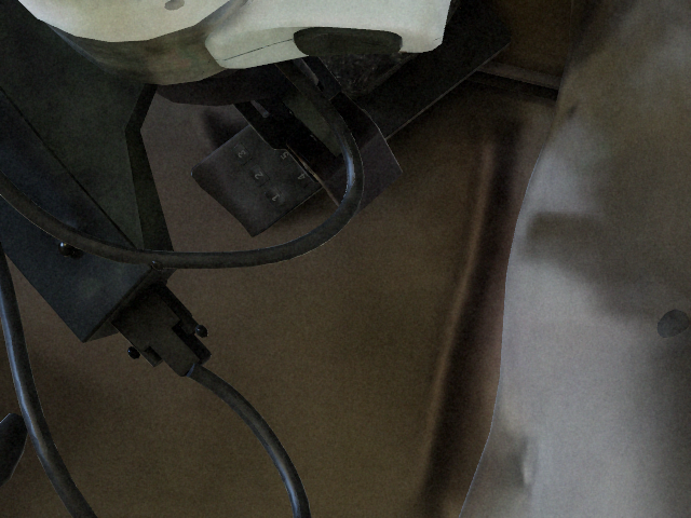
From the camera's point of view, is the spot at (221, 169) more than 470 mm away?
Yes.
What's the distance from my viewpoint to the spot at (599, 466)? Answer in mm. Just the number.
535
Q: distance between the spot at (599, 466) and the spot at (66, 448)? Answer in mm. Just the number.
233
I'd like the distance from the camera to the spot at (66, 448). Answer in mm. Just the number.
618
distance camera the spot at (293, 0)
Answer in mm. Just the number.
391
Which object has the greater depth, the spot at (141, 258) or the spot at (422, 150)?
spot at (422, 150)
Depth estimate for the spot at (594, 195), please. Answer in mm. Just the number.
586
